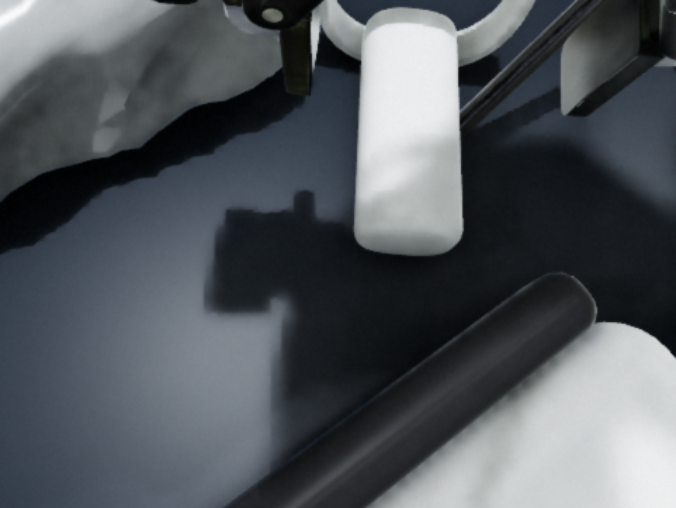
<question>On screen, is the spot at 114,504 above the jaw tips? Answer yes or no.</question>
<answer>No.</answer>
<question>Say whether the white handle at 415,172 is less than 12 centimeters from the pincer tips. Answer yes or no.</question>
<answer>Yes.</answer>
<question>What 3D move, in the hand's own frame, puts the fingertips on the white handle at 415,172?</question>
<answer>0.4 centimeters right, 1.3 centimeters down, 4.8 centimeters forward.</answer>
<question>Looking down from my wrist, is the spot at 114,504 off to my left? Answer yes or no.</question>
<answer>Yes.</answer>
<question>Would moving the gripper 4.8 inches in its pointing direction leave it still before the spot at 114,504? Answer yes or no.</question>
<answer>No.</answer>
